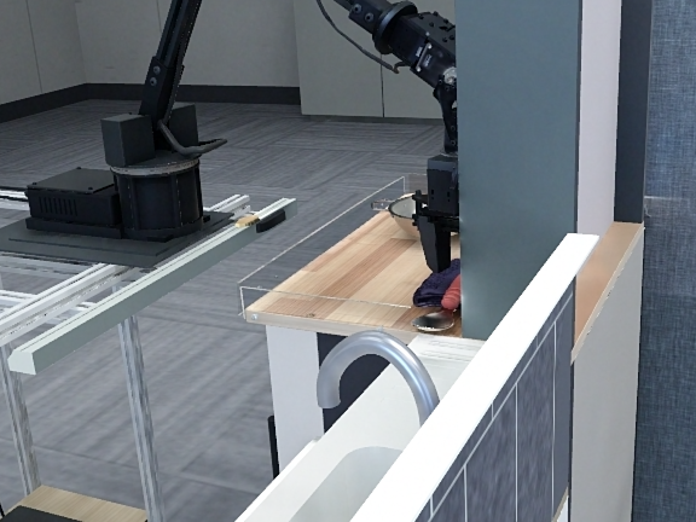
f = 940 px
Say the depth of point (688, 496).
Options: 71 inches | 46 inches | 30 inches
Answer: 46 inches
camera to point (191, 416) distance pls
Options: 110 inches | 161 inches | 52 inches | 75 inches
Answer: 75 inches
Is point (661, 21) farther from the camera than the spoon near (442, 317), or is it the other way around?
Options: point (661, 21) | the spoon near (442, 317)
Answer: point (661, 21)
How far away from the viewer does point (441, 24) sit?
Options: 31 inches | 10 inches | 15 inches | 21 inches
Answer: 31 inches
By how much does the camera's distance to point (175, 361) exceed its distance to point (650, 127)?
Options: 82 inches | 44 inches
Answer: 44 inches
Does point (69, 191) fall at a range of less than 100 inches from the camera?
Options: Yes | No
Answer: Yes
